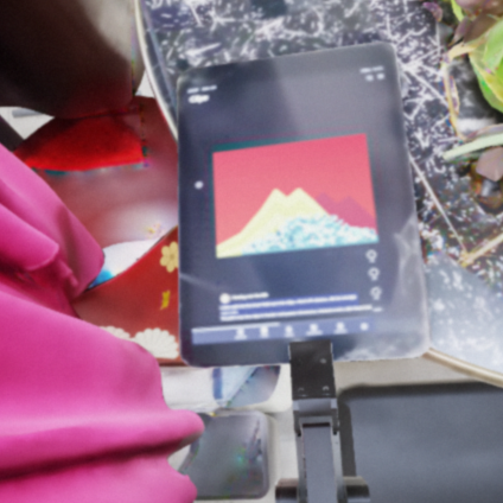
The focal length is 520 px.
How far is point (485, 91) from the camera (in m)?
0.37
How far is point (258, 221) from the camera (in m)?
0.38
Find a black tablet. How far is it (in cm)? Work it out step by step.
Location: (281, 148)
Edge pixels: (178, 211), (415, 198)
Size in pixels = sqrt((415 - 178)**2 + (211 - 198)**2) = 237 px
Physical size ~ 17.2 cm
Depth = focal length * physical size / size in pixels = 520 * 17.2 / 237 = 37.7 cm
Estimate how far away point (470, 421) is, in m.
0.82
